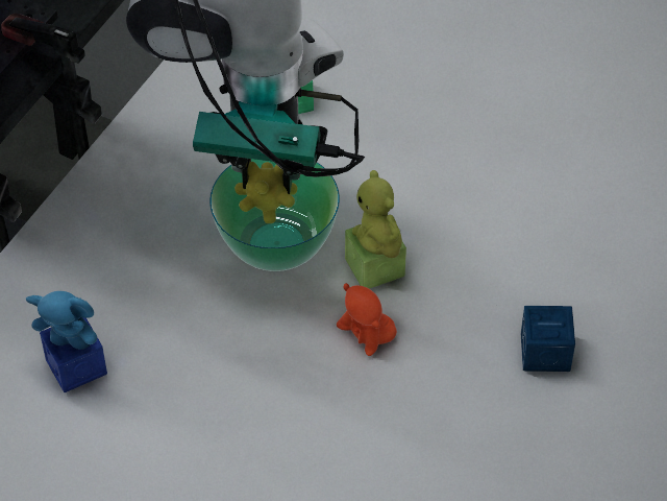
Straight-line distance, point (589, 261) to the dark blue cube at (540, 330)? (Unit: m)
0.17
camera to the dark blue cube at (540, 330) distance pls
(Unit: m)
1.89
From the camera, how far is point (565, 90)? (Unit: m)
2.20
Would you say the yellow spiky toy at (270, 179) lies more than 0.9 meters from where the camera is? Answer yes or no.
Yes.
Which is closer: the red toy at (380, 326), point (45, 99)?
red toy at (380, 326)
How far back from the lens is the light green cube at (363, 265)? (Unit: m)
1.96
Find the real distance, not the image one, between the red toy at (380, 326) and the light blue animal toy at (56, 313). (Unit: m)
0.37
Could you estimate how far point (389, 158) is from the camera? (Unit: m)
2.12
